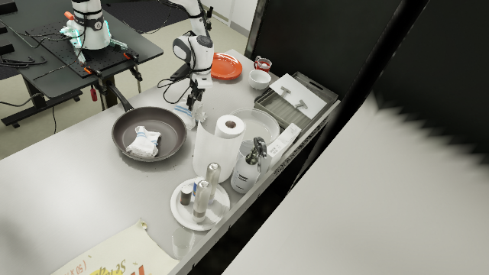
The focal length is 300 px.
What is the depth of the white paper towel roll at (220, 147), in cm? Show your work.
Physical span ≈ 17.1 cm
Edge pixels: (195, 139), (237, 153)
Apparent span = √((237 - 195)² + (153 - 139)²) = 44 px
Distance = focal length · physical span / apparent span = 300 · 17.1 / 44 = 116.6 cm
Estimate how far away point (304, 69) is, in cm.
183.8
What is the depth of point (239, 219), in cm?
219.9
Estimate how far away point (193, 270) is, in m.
1.890
